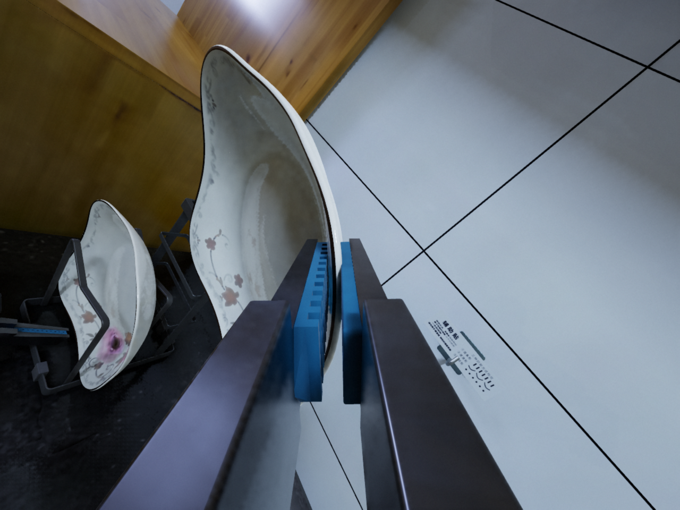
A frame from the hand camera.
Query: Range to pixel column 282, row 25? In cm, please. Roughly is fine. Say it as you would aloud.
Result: Fifty-two centimetres
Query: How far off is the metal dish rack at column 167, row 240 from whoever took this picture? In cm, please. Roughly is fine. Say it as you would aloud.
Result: Thirty-seven centimetres
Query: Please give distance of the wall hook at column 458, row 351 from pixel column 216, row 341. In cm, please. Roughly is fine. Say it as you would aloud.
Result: Forty-two centimetres
